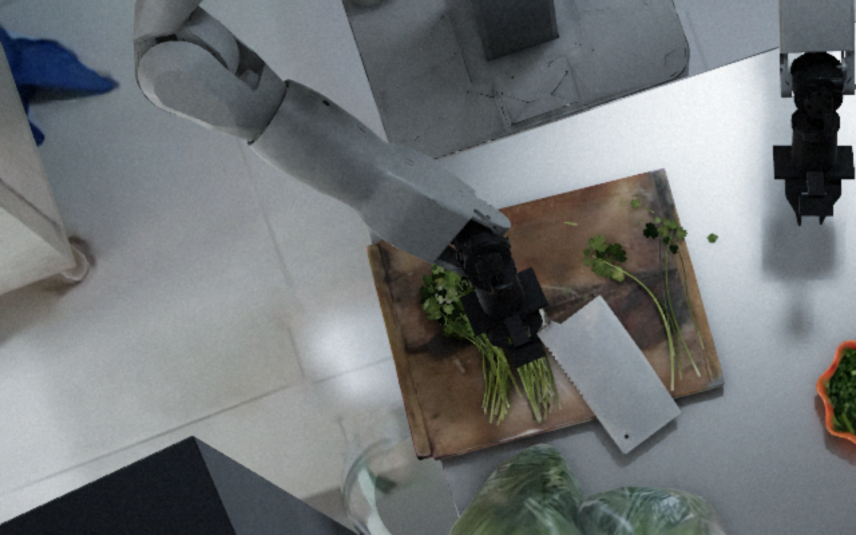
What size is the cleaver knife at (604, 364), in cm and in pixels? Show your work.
Real size: about 19.0 cm
Edges: (570, 317), (653, 432)
Apparent size = sqrt((653 - 570)^2 + (432 - 317)^2) = 142 px
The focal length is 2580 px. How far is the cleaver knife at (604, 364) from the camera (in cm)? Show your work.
Depth = focal length * real size / apparent size = 2580 * 19.0 / 142 = 345.2 cm
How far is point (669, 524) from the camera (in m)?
3.325
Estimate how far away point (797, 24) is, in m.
3.187
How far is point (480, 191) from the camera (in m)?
3.525
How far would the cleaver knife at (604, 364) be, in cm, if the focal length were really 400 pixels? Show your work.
Depth = focal length * real size / apparent size = 400 * 19.0 / 142 = 53.5 cm
